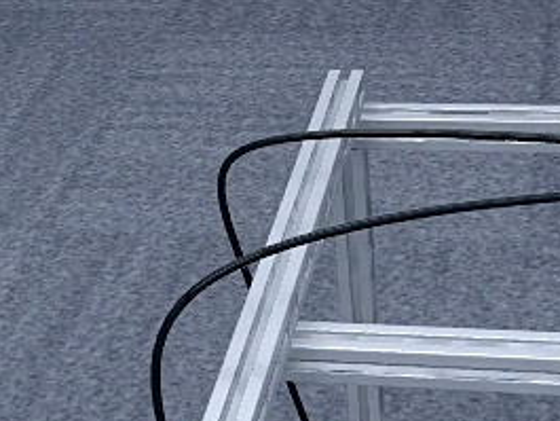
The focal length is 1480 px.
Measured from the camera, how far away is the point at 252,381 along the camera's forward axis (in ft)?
1.96

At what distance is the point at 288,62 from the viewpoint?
2.22 meters

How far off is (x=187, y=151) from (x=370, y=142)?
119.9 cm

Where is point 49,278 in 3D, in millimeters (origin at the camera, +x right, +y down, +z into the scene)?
(-277, 81, 1776)

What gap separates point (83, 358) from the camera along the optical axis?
1.63 metres

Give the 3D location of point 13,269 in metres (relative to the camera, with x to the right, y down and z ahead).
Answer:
(-0.324, 0.072, 1.799)

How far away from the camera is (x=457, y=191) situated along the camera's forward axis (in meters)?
1.86

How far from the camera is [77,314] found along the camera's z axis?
1.71m

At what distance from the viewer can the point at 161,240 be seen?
5.994 ft

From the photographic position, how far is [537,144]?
0.81m

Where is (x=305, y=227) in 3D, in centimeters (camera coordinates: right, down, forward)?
(1.2, 0.8, 69.3)

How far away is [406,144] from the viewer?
825 millimetres

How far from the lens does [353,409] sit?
935 mm
